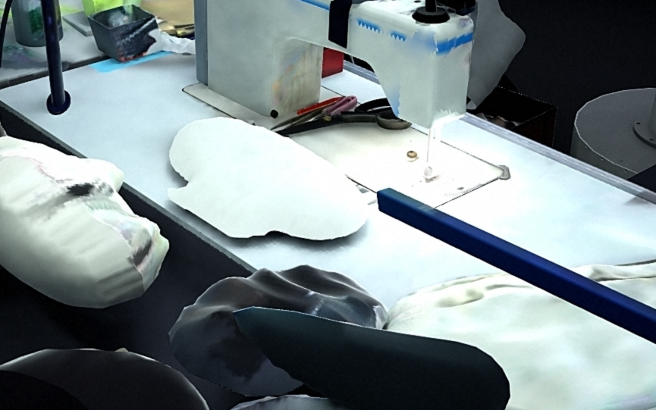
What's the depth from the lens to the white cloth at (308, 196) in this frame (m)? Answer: 1.34
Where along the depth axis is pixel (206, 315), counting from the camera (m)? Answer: 1.08
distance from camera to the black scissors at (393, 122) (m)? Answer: 1.59
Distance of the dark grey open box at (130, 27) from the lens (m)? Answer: 1.80
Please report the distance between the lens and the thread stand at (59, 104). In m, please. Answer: 1.64
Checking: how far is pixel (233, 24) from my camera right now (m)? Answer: 1.62
